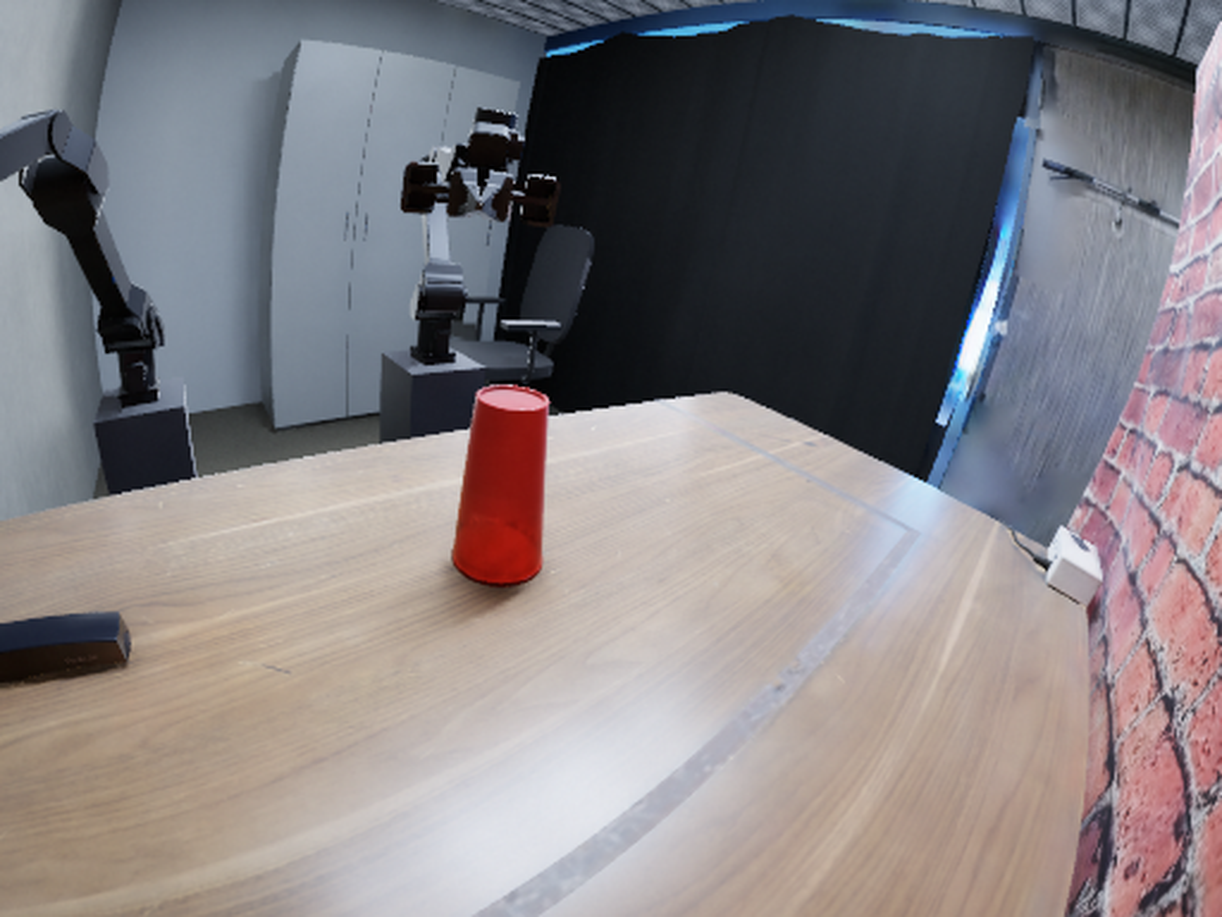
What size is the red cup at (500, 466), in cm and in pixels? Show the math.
True size ≈ 15.0 cm
Opposite edges: (496, 587), (503, 384)
Size in the image = sqrt((503 - 496)^2 + (587 - 384)^2) = 203 px
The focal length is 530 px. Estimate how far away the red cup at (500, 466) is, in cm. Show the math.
Depth = focal length * true size / size in the image = 530 * 15.0 / 203 = 39.2 cm
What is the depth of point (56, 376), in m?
1.12
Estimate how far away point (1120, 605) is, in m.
0.38
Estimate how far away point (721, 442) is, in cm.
75.3
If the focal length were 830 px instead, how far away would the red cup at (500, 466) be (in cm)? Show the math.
Depth = focal length * true size / size in the image = 830 * 15.0 / 203 = 61.3 cm
